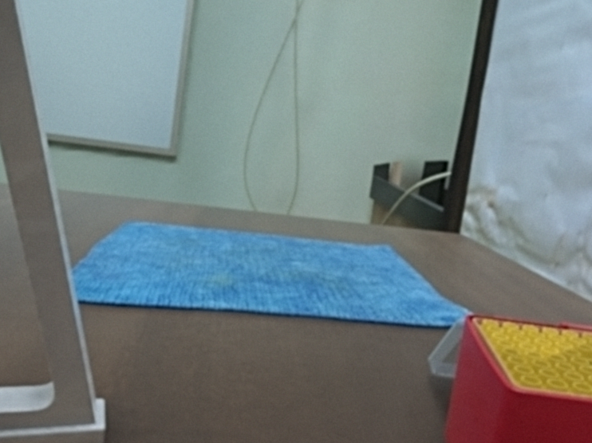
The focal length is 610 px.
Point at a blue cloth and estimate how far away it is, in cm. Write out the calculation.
Location: (308, 280)
Endpoints: (80, 260), (430, 285)
Span in pixels = sqrt((430 - 80)**2 + (285 - 260)**2) = 351 px
True span ~ 30.6 cm
Distance from the camera = focal length * true span / span in pixels = 610 * 30.6 / 351 = 53.2 cm
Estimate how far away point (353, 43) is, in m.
1.757
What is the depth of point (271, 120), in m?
1.732
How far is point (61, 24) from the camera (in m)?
1.580
